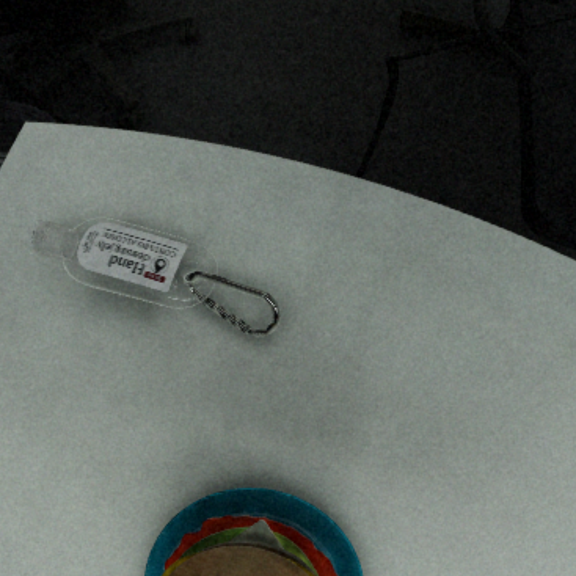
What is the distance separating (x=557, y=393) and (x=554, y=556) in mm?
83

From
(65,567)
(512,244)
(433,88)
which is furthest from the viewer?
(433,88)

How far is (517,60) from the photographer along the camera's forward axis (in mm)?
281

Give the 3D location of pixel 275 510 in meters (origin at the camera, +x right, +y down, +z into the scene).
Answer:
(-0.005, 0.096, 0.189)

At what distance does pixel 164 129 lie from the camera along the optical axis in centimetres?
117.0

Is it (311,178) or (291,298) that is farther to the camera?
(311,178)

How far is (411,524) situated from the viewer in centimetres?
18.9

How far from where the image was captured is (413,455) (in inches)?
7.84

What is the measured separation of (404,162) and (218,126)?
465 millimetres

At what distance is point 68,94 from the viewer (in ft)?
4.038

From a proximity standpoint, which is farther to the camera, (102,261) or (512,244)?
(512,244)

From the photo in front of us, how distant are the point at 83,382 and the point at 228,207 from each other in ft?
0.366

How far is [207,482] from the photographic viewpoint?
0.644 feet

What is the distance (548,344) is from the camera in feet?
0.707

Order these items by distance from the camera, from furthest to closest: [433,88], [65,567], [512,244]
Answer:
[433,88]
[512,244]
[65,567]

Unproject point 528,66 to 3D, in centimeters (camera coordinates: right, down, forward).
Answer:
(16.0, -16.2, 27.8)

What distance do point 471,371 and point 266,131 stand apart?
105.3 centimetres

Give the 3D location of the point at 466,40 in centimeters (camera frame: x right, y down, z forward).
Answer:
(12.4, -18.6, 29.8)

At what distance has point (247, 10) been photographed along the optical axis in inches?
51.84

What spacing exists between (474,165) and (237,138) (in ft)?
1.942

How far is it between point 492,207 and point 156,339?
3.504ft

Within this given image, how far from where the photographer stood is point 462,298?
22.2 cm

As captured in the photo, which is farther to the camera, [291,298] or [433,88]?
[433,88]
